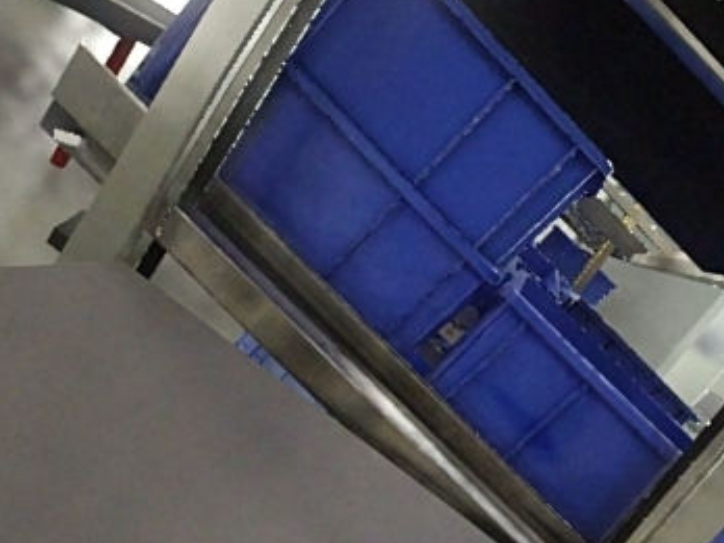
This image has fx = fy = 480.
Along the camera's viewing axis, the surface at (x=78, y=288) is 49.2cm out.
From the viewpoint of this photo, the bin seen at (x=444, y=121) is 53.3cm away.
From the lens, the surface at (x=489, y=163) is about 51.7cm away.
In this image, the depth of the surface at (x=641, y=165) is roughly 85.0cm.
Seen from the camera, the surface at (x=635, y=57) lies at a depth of 55.2cm.
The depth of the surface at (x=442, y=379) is 54.9cm.
